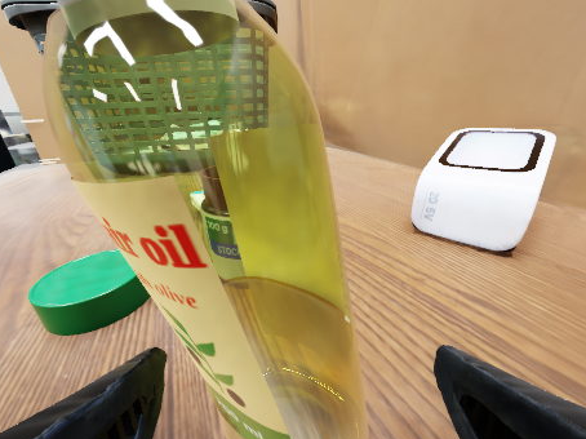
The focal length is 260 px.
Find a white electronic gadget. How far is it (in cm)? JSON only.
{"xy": [478, 203], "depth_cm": 21.8}
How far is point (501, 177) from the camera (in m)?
0.214
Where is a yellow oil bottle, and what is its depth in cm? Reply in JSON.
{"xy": [196, 138], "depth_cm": 3.4}
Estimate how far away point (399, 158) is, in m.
0.552
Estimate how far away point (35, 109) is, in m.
0.655
